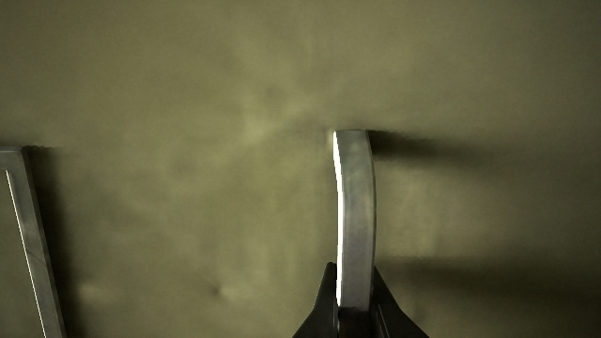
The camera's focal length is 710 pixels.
From the camera's viewpoint, the farther of the spot at pixel (580, 288) and the spot at pixel (103, 140) is the spot at pixel (580, 288).
The range from the camera to the spot at pixel (175, 222) is 0.21 m.
The range from the camera to the spot at pixel (188, 265) is 0.22 m.
From the lens, the spot at pixel (40, 299) is about 0.22 m away.
Going straight from the spot at pixel (85, 253) to the spot at pixel (580, 288) covers 0.16 m.
The spot at pixel (440, 152) lies at a distance from the spot at pixel (175, 222) of about 0.08 m.
The spot at pixel (85, 253) appears at a camera distance of 0.22 m.
Measured point to point, the spot at pixel (40, 299) and the spot at pixel (188, 265) are 0.05 m apart.
